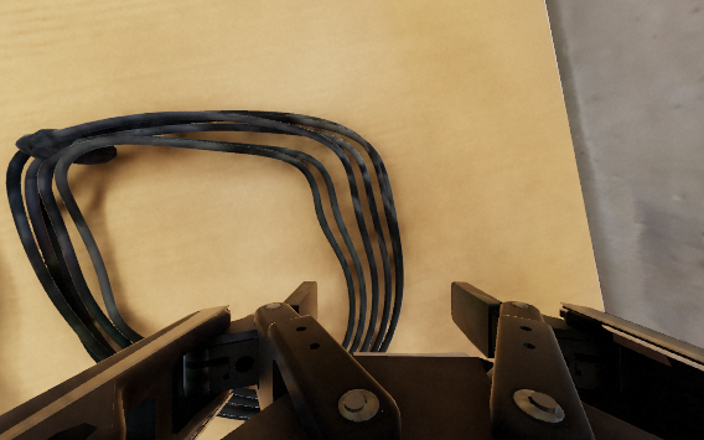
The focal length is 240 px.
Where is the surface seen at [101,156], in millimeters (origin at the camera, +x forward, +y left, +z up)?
(143, 144, 37)

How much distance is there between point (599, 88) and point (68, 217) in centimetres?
36.0

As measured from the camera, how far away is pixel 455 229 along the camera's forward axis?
0.572 ft

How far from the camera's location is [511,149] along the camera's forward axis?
0.571ft

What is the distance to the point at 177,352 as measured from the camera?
6.1cm

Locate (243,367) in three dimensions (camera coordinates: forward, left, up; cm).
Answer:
(7.6, 3.3, -4.5)

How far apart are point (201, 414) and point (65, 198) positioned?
0.512ft

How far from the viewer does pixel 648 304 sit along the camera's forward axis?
0.16m

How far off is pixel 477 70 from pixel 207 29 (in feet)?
0.62

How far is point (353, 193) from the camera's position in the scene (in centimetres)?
14.1

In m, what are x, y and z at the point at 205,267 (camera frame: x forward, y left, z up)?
(0.165, 0.098, -0.031)

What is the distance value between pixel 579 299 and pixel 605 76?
164mm

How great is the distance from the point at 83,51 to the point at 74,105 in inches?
1.37

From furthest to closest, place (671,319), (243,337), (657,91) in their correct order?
1. (671,319)
2. (657,91)
3. (243,337)

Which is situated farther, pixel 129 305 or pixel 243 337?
pixel 129 305

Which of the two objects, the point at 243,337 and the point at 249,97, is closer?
the point at 243,337

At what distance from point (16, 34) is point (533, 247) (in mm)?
373

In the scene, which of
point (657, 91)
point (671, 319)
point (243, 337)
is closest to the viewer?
point (243, 337)

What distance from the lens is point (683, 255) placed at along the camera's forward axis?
13.3 centimetres

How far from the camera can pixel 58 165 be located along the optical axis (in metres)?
0.13

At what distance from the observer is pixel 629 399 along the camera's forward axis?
2.59 inches

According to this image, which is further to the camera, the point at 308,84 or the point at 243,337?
the point at 308,84

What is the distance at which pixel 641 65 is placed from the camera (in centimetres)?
12.9
